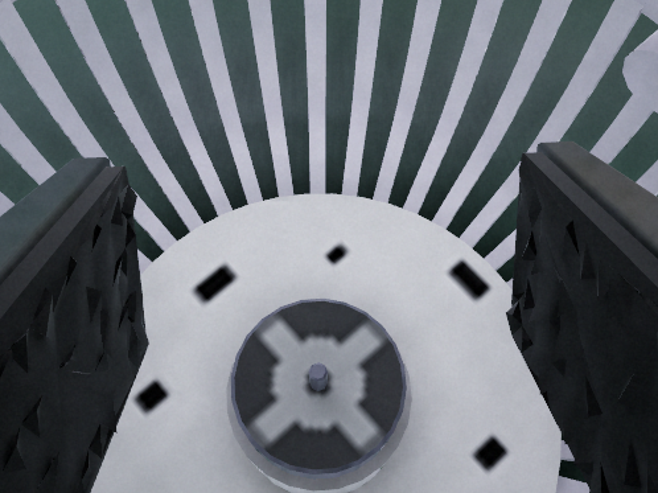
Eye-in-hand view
Is the white fan housing at [259, 346] less than 20 centimeters out from the lens?
Yes

Camera-to-surface at [221, 362] range?
Approx. 15.1 centimeters

The surface at [613, 12] is how far from the camera?
Approx. 13.0 centimeters

